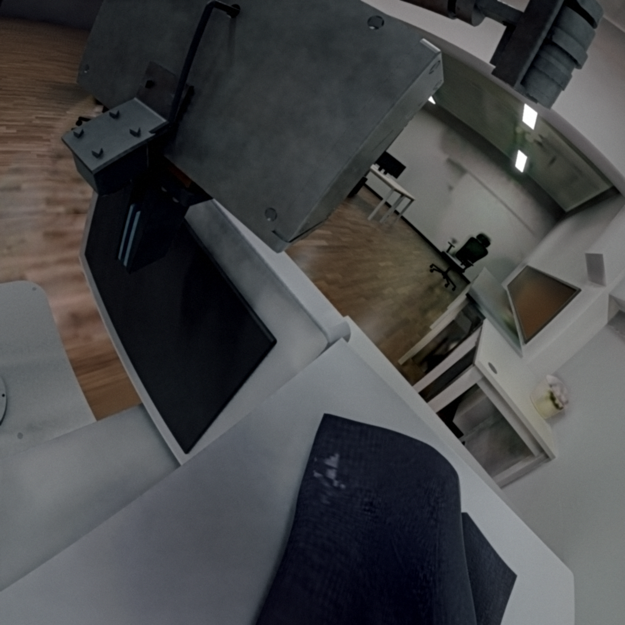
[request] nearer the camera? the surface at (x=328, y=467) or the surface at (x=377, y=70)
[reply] The surface at (x=377, y=70) is closest.
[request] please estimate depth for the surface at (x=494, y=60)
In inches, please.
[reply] Close to 8.6 in.
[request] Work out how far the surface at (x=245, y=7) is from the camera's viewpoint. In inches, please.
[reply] Maybe 2.7 in.
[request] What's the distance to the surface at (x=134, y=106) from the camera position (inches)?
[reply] The surface at (x=134, y=106) sits about 3.7 in away.
